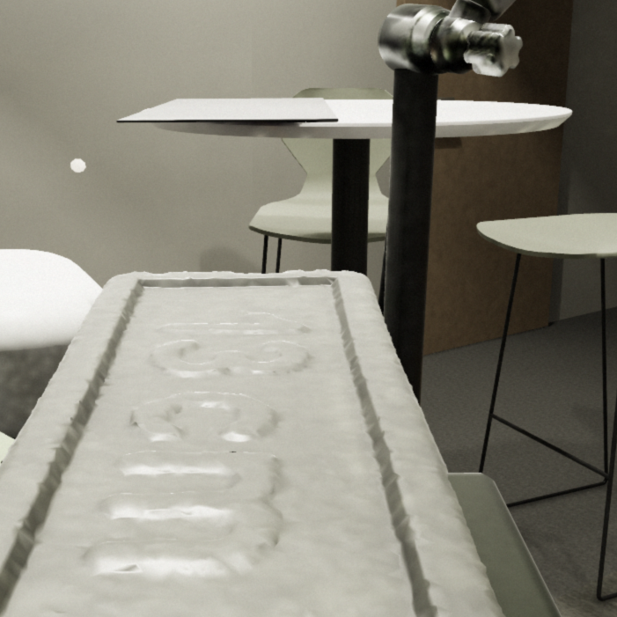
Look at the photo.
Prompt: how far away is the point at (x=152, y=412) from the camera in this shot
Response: approximately 119 mm

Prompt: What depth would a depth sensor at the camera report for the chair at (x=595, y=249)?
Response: approximately 1944 mm

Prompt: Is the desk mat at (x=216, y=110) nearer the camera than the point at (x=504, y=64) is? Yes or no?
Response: no

